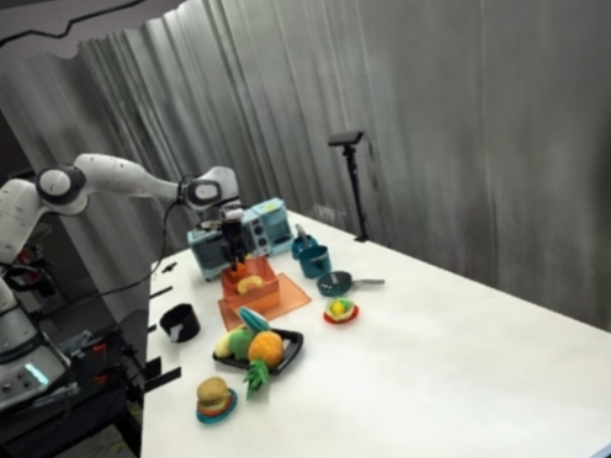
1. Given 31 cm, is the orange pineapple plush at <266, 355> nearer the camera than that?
No
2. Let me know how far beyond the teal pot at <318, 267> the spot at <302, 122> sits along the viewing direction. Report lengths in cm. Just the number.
101.3
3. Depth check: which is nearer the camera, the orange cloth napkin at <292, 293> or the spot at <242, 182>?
orange cloth napkin at <292, 293>
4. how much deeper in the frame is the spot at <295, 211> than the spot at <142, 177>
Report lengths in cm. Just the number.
167.3
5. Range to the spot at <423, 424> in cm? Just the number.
54.7
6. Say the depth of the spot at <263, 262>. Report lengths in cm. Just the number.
122.7
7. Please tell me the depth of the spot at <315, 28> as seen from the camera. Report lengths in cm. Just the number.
153.9
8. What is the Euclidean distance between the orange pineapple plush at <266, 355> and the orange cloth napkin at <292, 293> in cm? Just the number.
37.8
